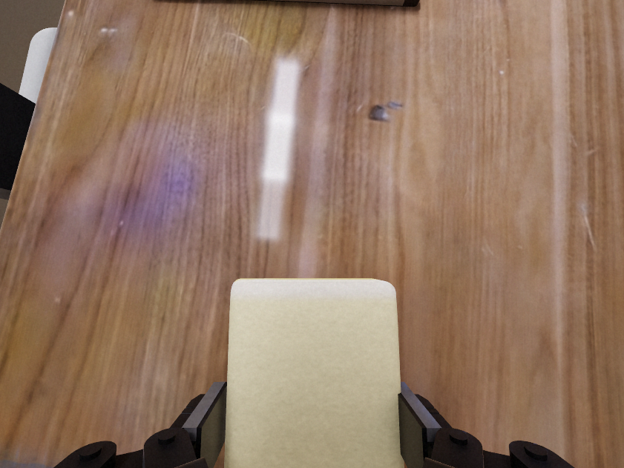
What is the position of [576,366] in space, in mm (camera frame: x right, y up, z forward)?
(172, -85, 188)

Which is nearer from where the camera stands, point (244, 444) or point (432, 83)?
point (244, 444)

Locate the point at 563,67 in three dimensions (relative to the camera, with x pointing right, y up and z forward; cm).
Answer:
(19.2, 12.9, 20.9)

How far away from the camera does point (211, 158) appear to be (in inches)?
7.64

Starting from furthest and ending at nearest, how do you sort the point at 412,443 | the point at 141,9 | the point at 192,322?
1. the point at 141,9
2. the point at 192,322
3. the point at 412,443

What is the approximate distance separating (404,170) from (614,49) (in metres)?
0.194

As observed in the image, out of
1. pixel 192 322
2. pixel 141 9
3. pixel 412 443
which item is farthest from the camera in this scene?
pixel 141 9

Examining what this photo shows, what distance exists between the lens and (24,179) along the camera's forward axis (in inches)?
7.43

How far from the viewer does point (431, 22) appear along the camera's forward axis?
21.0 centimetres

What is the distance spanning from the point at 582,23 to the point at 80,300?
428 mm

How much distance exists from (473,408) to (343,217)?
0.147 meters

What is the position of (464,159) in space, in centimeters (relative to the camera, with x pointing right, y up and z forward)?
(11.0, 5.5, 19.9)

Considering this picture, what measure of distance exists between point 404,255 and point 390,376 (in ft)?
0.306

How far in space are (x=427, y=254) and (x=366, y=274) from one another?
0.145 ft

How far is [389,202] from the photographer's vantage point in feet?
0.639

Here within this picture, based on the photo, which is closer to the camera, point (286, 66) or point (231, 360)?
point (231, 360)

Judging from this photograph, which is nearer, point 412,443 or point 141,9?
point 412,443

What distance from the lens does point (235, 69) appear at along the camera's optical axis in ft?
0.661

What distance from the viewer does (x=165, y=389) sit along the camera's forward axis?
7.03 inches

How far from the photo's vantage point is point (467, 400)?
7.23 inches

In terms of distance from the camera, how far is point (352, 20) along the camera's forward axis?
20.8 cm

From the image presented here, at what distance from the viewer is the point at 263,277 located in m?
0.187

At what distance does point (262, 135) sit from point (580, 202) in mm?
233
